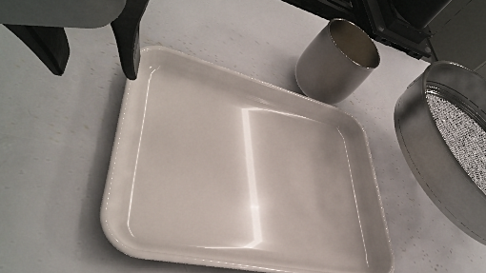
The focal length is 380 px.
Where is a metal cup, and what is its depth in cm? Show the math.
Location: (344, 72)
Opposite edges: (306, 95), (364, 32)
Apparent span = sqrt((364 - 306)^2 + (95 - 32)^2) = 86 px
Real span: about 9.6 cm
Depth = focal length * real span / apparent span = 380 * 9.6 / 86 = 42.4 cm
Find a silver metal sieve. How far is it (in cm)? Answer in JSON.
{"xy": [442, 75], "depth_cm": 42.7}
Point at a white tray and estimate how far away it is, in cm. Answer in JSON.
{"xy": [246, 181], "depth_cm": 32.9}
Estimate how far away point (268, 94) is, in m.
0.386
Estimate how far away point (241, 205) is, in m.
0.314
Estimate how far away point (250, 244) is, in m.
0.300
